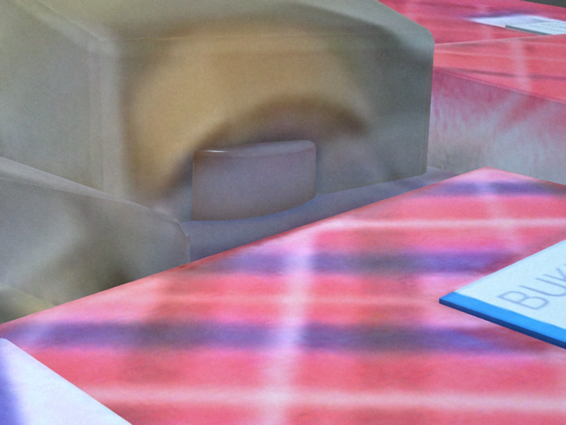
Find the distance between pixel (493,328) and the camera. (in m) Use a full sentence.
The camera is separated from pixel (493,328) by 0.248 m.
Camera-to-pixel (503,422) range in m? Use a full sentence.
In camera coordinates, pixel (503,422) has a depth of 0.209 m.
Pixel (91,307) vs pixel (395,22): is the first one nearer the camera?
Yes.
